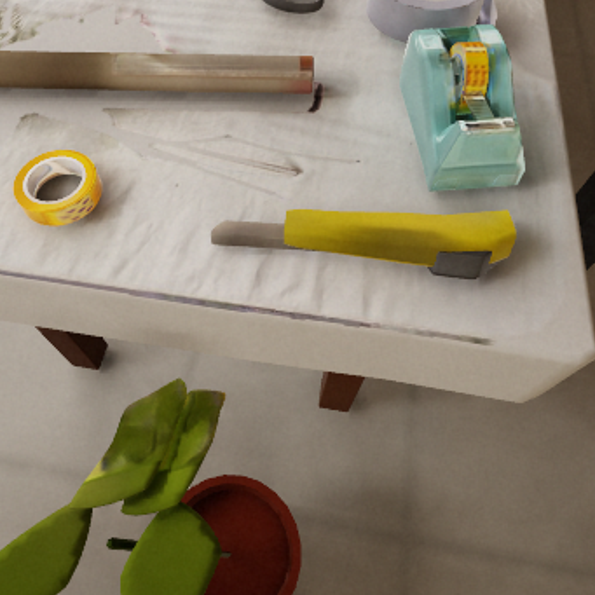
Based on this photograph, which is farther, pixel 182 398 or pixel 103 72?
pixel 103 72

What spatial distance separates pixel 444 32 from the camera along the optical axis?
12.85 inches

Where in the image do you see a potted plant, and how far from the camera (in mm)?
[224,587], 470 mm

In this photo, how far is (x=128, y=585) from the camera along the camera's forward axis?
230 millimetres

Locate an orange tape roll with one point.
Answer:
(75,210)

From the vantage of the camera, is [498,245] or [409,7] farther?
[409,7]

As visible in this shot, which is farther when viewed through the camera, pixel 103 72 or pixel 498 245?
pixel 103 72

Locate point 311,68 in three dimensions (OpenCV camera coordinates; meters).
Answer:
(0.007, -0.147, 0.329)

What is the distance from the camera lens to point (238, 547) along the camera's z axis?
19.14 inches

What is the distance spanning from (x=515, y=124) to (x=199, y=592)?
0.937ft

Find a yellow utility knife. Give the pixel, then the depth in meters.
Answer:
[471, 245], 0.268 meters

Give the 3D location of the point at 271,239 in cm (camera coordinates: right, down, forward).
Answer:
(-1.6, -3.1, 27.9)

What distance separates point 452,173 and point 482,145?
21 millimetres

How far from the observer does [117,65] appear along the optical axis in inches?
12.77

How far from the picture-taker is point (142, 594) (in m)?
0.229

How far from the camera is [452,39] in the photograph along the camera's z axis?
32.7 cm

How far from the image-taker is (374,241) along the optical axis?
27.0 centimetres

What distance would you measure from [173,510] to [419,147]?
251mm

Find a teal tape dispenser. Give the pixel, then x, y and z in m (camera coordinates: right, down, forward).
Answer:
[442, 103], at (0.082, -0.113, 0.303)

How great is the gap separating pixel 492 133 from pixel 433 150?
3.2 centimetres

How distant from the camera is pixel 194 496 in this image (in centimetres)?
48.4
